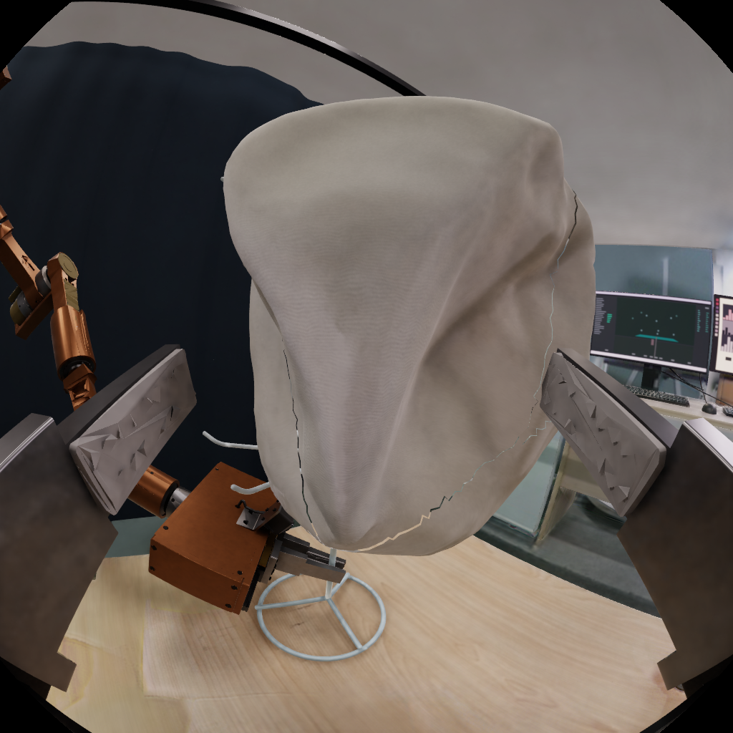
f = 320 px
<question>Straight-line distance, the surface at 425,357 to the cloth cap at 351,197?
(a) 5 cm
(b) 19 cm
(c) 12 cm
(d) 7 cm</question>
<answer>d</answer>
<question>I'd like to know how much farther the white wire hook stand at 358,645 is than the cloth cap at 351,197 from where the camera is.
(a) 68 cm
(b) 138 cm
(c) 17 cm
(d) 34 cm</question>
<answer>c</answer>
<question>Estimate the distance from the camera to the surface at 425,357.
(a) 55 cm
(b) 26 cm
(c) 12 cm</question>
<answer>c</answer>
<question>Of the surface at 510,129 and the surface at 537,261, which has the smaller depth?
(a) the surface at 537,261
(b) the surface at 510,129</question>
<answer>b</answer>
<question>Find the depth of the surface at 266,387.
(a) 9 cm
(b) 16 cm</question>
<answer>b</answer>
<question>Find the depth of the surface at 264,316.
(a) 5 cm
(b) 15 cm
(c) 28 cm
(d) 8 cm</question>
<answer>b</answer>
